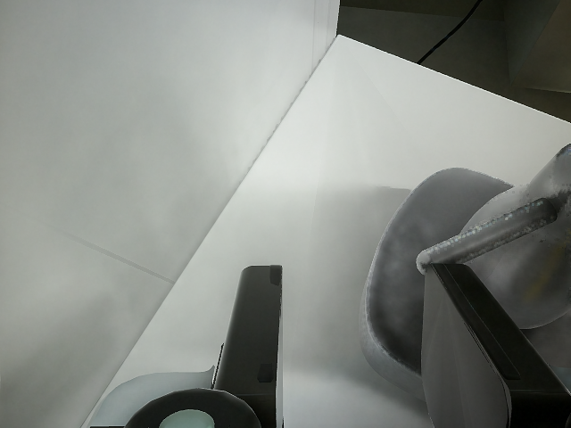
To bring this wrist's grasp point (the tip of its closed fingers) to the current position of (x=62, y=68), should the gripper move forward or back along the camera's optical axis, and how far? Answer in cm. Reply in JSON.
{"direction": "back", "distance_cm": 1.8}

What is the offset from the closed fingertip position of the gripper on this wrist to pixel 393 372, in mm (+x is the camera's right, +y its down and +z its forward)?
(14, 19, 38)

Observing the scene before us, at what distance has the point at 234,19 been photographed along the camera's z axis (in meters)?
0.117

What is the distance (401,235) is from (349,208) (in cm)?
2.4

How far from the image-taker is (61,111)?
0.079 m

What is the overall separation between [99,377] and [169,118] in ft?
0.211

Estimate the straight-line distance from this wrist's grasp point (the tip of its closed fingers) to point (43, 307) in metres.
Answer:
0.052

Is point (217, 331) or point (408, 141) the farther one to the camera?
point (408, 141)

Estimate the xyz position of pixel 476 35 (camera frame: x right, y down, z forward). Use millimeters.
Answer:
(459, -429, 1368)

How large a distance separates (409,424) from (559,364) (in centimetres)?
3.6

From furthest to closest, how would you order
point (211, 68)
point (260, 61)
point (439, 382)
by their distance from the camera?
point (260, 61) → point (211, 68) → point (439, 382)

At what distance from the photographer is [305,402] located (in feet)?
0.447

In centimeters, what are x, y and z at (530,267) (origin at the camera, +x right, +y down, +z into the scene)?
(4.5, 1.0, 10.6)

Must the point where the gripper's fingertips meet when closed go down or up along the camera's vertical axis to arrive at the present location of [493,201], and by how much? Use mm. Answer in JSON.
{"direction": "up", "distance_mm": 20}

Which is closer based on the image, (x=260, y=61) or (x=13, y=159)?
(x=13, y=159)

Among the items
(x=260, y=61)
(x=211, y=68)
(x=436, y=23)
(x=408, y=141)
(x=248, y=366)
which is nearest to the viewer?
(x=248, y=366)

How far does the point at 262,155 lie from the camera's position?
0.554 ft

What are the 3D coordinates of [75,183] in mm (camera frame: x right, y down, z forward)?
(-33, -5, 90)

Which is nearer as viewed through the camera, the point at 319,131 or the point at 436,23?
the point at 319,131

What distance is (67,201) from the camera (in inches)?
3.55

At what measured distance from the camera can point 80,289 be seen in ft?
0.348

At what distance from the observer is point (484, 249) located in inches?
3.62

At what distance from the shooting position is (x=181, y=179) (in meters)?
0.127

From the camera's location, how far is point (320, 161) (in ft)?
0.551

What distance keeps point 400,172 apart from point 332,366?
0.060 m

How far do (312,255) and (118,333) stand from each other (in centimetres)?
5.4

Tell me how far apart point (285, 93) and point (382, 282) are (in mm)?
66
